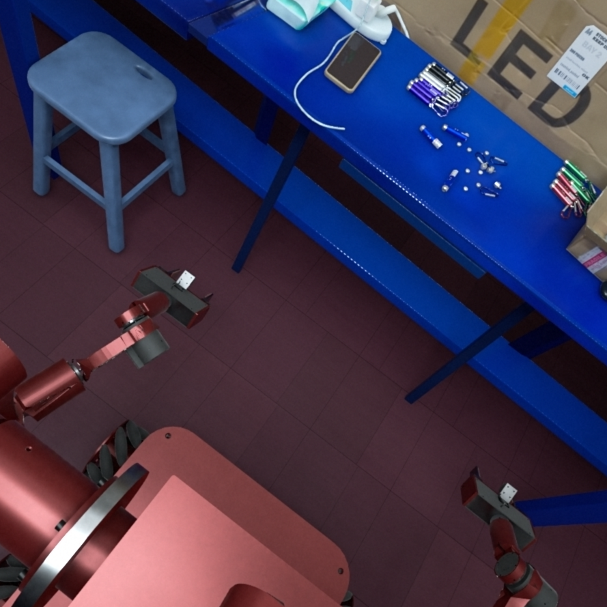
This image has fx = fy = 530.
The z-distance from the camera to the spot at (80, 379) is 0.94 m.
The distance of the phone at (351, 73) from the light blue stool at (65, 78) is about 0.70 m.
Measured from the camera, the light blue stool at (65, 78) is 1.32 m away.
